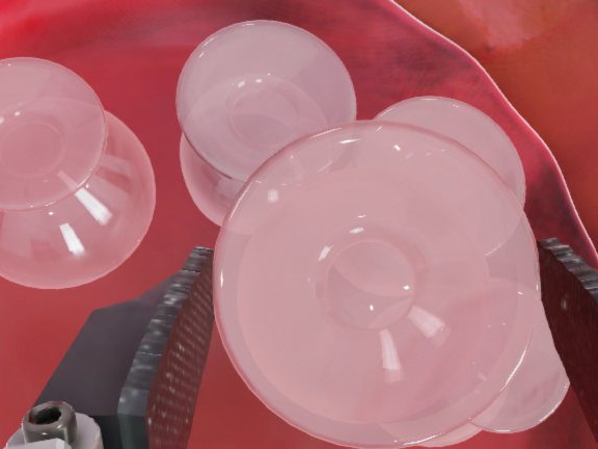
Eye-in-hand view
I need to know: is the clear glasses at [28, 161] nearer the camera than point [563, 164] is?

yes

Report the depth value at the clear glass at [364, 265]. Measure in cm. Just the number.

13.3

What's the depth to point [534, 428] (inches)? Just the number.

12.4

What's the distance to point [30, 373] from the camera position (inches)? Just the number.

11.8

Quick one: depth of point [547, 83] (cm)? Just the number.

37.9

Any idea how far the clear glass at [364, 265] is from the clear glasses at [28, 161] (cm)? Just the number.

16.4

